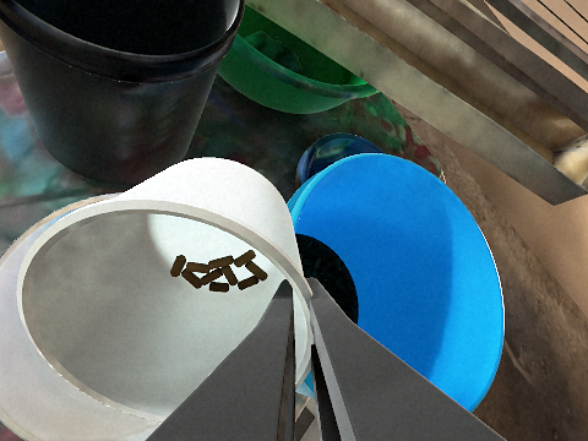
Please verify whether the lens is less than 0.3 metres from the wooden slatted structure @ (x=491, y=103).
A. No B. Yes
A
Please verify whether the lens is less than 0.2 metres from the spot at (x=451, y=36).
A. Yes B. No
B
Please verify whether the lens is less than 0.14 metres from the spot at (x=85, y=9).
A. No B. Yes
A
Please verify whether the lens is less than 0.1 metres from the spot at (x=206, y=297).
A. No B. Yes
A
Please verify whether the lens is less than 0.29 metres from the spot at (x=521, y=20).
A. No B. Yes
A
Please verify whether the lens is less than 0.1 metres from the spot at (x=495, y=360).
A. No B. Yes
A
